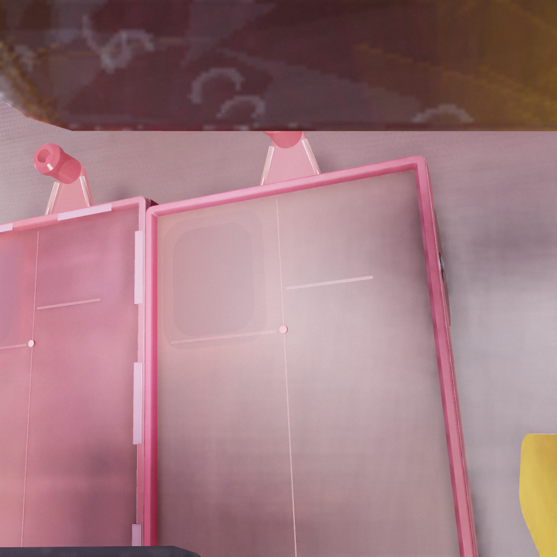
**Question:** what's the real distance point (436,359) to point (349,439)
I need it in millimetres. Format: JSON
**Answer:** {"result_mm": 25}

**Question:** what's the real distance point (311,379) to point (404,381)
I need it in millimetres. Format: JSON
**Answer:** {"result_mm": 21}

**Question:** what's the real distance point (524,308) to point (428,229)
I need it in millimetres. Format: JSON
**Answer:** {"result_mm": 51}

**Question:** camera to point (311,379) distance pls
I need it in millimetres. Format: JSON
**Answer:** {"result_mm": 132}

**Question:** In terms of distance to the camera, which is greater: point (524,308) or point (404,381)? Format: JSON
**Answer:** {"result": "point (524,308)"}

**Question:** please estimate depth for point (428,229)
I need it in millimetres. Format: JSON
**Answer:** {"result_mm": 129}

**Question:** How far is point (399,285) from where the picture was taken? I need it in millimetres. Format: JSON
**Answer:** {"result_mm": 130}

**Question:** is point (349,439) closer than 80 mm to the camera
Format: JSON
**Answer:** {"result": false}

